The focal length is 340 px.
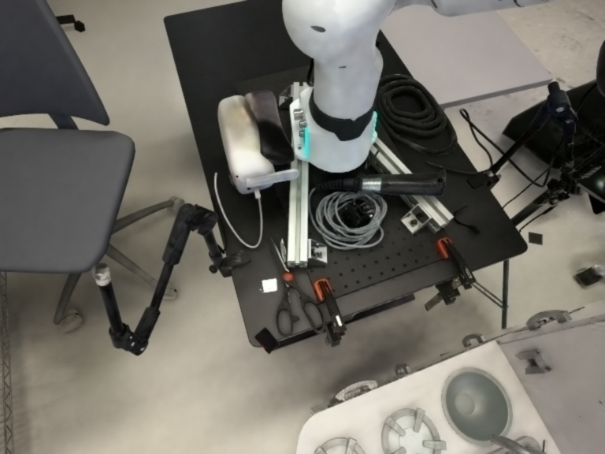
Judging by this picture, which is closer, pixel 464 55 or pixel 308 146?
pixel 308 146

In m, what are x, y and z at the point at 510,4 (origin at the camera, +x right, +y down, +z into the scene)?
(0.203, -0.217, 0.333)

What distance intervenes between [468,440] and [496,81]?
958mm

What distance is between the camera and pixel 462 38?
1.08 m

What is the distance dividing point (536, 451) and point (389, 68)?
0.97 metres

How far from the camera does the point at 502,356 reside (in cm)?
85.6

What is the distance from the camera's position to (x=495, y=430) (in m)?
0.80

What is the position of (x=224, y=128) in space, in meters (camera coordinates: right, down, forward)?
(-0.144, -0.181, 0.626)

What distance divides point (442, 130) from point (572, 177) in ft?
0.92

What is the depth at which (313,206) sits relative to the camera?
73.1 cm

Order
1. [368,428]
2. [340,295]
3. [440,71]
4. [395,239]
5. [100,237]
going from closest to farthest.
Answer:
[340,295], [395,239], [368,428], [100,237], [440,71]

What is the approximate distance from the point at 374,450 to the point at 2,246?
3.558 feet

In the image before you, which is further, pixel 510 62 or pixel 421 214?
pixel 510 62

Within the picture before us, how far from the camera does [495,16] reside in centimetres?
113.1

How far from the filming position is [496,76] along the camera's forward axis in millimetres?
1011

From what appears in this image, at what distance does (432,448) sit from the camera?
2.454 feet

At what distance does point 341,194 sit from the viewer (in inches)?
28.52
